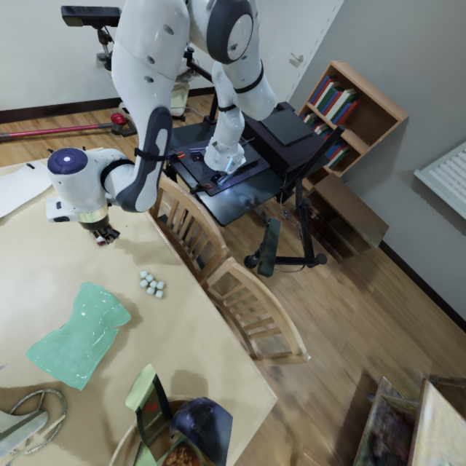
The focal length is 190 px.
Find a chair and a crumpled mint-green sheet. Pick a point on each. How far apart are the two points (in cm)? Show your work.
Chair: pixel (244, 275), depth ≈ 76.0 cm
Crumpled mint-green sheet: pixel (83, 330), depth ≈ 53.3 cm
Offset across the image ≈ 46.5 cm
Depth offset = 76.0 − 53.3 = 22.7 cm
Straight-line distance = √(offset across the image² + depth offset²) = √(46.5² + 22.7²) = 51.7 cm
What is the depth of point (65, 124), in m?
1.825
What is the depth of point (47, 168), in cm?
38.6
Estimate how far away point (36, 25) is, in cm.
136.7
